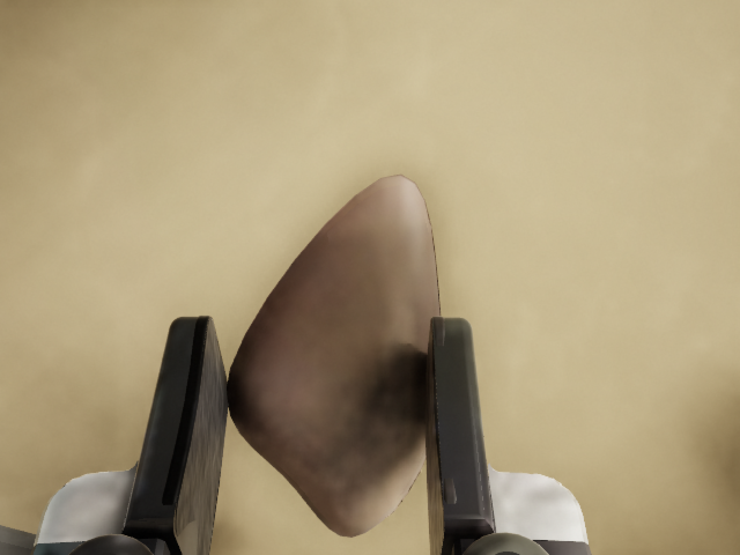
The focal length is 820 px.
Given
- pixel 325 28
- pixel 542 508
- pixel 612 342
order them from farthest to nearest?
pixel 612 342
pixel 325 28
pixel 542 508

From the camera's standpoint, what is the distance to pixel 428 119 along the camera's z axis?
0.150 meters

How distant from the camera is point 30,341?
0.159 metres

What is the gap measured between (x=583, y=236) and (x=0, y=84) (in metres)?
0.110

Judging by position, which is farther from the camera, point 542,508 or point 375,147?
point 375,147

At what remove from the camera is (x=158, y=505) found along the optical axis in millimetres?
104

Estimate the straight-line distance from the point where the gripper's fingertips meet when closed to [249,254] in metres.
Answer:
0.030

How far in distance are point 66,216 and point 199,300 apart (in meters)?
0.029

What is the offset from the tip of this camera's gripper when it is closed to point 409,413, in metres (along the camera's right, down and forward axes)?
(0.014, 0.011, 0.002)

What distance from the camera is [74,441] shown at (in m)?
0.166

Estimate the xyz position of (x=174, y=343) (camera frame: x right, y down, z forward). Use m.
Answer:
(-0.029, 0.010, 0.123)

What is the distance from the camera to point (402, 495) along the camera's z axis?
146 millimetres

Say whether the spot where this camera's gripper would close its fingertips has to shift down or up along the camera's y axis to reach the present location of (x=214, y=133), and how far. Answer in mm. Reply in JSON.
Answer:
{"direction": "up", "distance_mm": 38}

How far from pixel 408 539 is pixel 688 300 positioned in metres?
0.077

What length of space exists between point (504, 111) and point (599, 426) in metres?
0.069

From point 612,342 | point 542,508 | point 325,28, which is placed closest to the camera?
point 542,508

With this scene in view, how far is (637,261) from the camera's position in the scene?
0.526 feet

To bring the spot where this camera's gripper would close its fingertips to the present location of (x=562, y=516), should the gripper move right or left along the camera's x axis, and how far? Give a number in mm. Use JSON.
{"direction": "right", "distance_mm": 33}

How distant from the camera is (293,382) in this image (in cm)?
13.5

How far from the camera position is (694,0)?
0.146m

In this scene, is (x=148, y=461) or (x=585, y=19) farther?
(x=585, y=19)

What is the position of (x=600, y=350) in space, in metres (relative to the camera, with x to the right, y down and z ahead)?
(0.047, 0.015, 0.166)

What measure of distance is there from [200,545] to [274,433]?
2.5cm

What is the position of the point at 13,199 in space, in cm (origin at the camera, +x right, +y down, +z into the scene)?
(-6.6, -1.4, 15.0)

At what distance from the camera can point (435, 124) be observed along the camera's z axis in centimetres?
15.0

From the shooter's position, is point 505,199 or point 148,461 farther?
point 505,199

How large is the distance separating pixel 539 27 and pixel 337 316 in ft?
0.208
